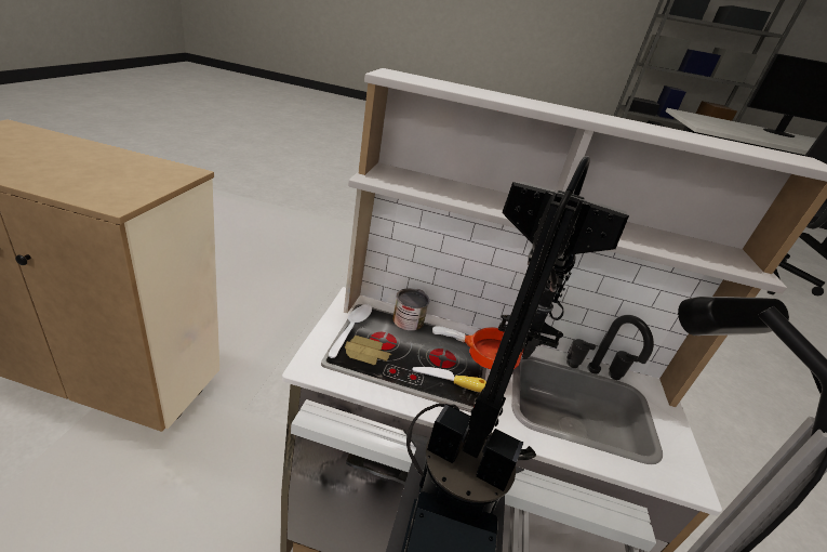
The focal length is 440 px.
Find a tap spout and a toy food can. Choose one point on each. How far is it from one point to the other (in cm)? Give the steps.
Tap spout: at (616, 326), depth ≈ 79.0 cm
Toy food can: at (408, 301), depth ≈ 85.3 cm
Difference in the image plane ≈ 37.3 cm
Depth difference = 85.3 − 79.0 = 6.3 cm
Straight-line distance = √(difference in the image plane² + depth difference²) = √(37.3² + 6.3²) = 37.8 cm
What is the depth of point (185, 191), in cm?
101.3
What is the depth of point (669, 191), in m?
0.70
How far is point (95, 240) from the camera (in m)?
0.90
